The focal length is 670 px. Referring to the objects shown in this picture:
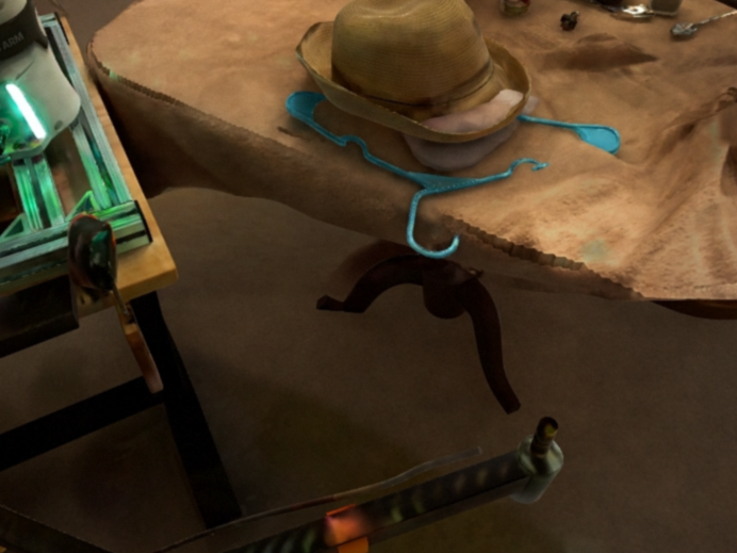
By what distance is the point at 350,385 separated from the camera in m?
1.511

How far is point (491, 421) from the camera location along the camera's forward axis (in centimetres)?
145.7

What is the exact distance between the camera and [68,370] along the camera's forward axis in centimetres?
152.9

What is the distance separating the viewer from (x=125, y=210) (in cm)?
75.6

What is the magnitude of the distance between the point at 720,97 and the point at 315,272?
41.50 inches

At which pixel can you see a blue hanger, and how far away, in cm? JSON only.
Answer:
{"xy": [433, 182], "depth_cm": 78.4}

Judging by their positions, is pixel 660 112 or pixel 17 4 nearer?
pixel 17 4

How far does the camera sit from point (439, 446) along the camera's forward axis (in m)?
1.417

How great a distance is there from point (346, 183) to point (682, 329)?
3.753 ft

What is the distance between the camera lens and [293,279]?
1.707m

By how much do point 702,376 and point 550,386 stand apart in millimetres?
348

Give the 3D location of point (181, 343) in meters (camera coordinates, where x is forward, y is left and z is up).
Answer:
(1.579, 0.441, -0.158)

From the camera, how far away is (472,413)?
1.468 m

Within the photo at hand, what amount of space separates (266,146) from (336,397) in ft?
2.544

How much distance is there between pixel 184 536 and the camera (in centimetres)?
129.3

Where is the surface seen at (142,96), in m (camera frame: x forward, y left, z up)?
(0.925, 0.314, 0.250)

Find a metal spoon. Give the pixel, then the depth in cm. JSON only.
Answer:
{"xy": [633, 10], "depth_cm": 104.7}

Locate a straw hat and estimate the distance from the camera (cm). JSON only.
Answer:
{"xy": [413, 78], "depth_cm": 78.8}

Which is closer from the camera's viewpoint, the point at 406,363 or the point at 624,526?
the point at 624,526

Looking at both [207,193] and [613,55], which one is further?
[207,193]
